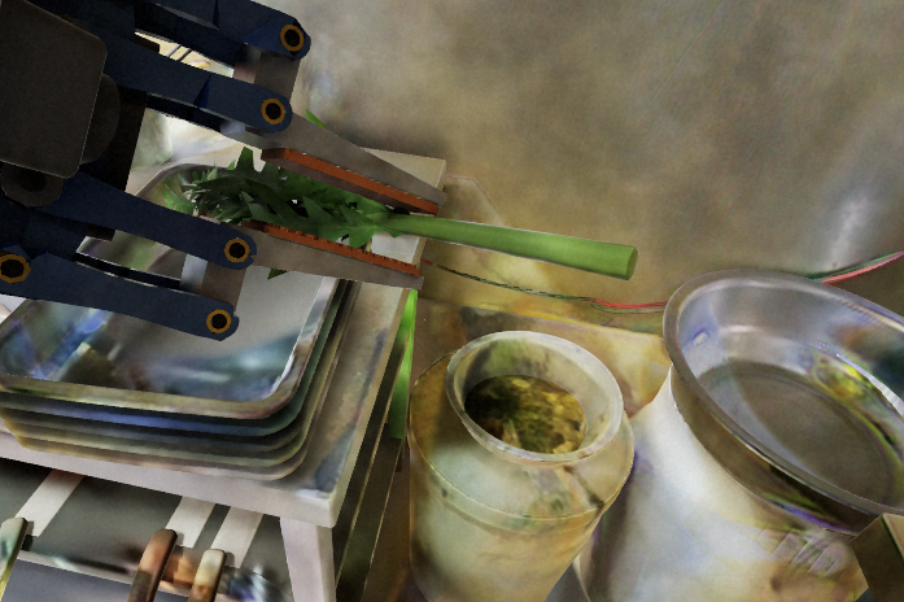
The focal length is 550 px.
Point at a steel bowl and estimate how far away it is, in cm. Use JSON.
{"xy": [798, 432], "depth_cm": 83.7}
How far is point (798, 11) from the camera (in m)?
0.726
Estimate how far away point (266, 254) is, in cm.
14.8
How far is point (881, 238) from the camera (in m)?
0.894
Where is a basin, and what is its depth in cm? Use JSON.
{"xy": [601, 396], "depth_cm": 88.8}
